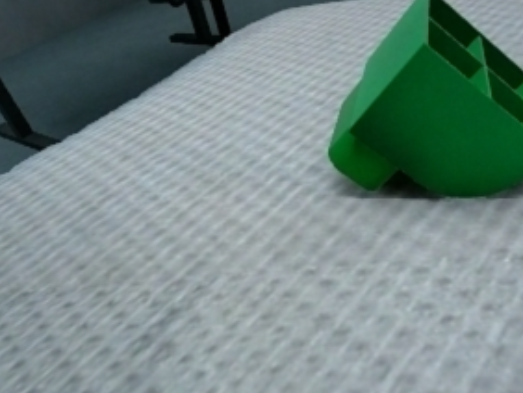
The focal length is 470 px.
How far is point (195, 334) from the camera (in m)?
0.15
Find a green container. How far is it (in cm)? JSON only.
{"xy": [442, 136], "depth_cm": 15.5}
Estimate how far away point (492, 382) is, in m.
0.12
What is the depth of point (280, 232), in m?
0.18
